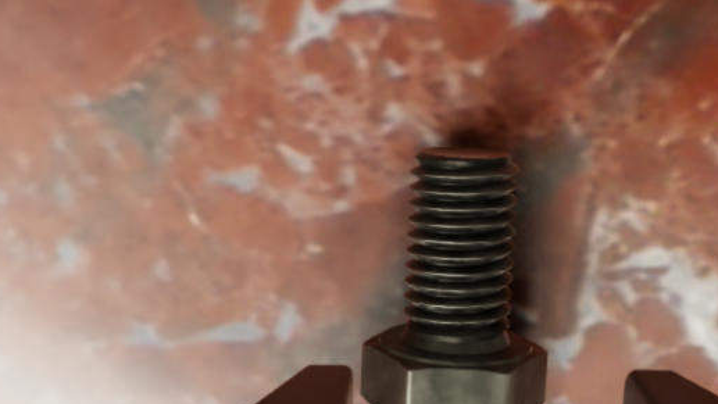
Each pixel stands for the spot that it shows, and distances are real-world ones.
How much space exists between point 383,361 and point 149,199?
0.039 metres

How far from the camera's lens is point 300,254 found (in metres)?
0.167

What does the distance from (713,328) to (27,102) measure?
0.097m

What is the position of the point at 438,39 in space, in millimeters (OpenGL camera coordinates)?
(10, 21, -157)

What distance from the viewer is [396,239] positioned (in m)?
0.166

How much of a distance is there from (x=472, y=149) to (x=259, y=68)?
0.029 metres

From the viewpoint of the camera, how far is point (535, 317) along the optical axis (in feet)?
0.553

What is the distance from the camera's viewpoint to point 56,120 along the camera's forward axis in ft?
0.532

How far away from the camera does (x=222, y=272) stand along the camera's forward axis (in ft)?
0.552

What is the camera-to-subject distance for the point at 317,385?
10.4 centimetres

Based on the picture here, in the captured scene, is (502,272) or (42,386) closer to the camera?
(502,272)

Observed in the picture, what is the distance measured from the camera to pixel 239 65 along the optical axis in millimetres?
159

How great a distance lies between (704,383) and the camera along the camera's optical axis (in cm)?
17.1

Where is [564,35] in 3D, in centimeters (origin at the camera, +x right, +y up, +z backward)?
(2.6, 2.1, -15.6)

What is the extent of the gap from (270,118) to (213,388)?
4.0cm
